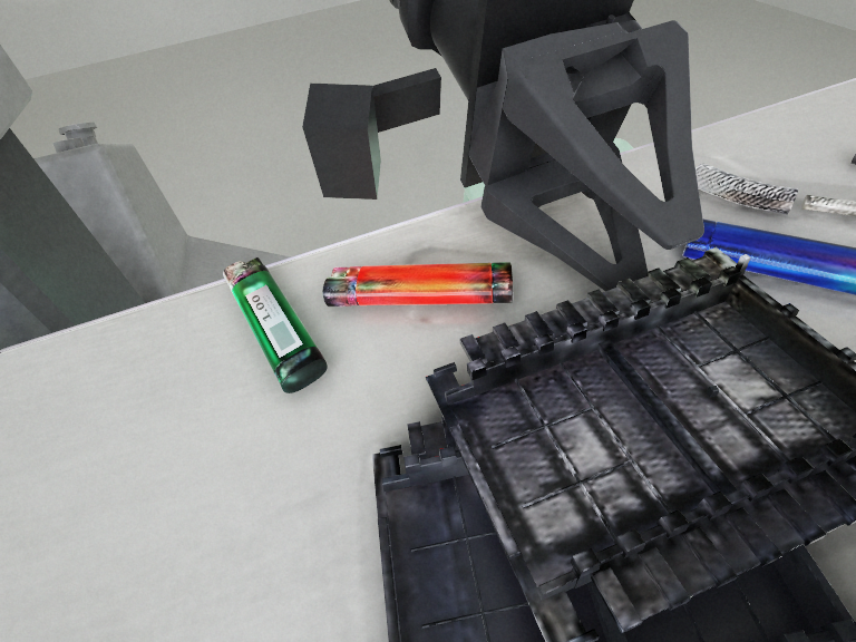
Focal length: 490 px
Length of the red lighter near [401, 284] (longest side)?
[A] 17.8 cm
[B] 8.5 cm
=> B
To grasp the green lighter near [298, 347], what opening width is needed?
[A] 3.7 cm
[B] 2.0 cm
=> B
For my depth test, please say which of the green lighter near [298, 347] and the black tray near [658, 517] is the farther object.
[A] the black tray
[B] the green lighter
=> B
